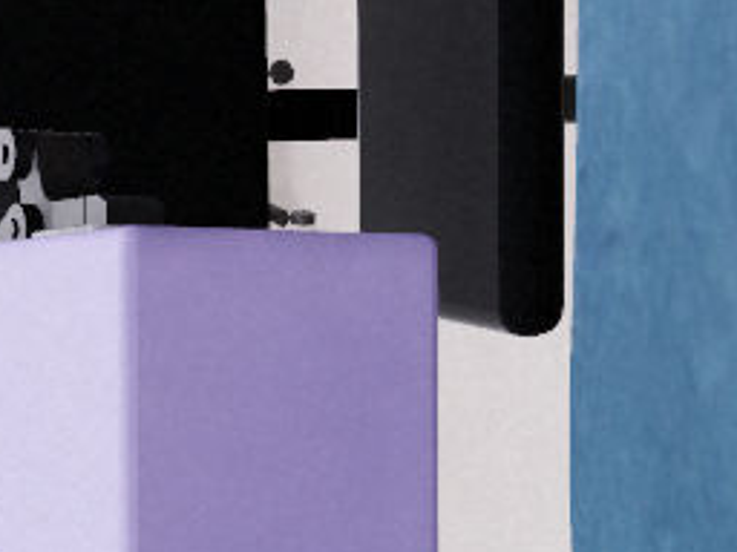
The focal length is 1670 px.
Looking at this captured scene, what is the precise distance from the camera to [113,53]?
1.84m

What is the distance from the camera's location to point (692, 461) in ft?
2.50

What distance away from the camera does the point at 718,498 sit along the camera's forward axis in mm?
741

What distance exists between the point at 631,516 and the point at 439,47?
91.1cm

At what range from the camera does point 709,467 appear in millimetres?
747

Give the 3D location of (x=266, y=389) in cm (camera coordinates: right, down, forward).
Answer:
(-1.9, 2.1, 30.7)

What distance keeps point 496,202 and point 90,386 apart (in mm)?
1250

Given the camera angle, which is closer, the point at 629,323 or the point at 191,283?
the point at 191,283

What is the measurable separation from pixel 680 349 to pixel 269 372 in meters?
0.49

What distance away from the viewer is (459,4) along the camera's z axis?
160.8 cm

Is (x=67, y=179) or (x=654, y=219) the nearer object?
(x=67, y=179)

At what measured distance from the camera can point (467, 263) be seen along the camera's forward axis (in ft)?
5.27

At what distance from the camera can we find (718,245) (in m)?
0.74

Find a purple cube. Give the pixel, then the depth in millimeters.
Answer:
(122, 349), 292 millimeters

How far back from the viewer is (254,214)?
189.8cm

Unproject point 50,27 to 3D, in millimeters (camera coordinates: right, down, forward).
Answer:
(-347, -273, 1811)

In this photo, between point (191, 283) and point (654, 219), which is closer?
point (191, 283)

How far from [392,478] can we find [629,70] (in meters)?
0.52
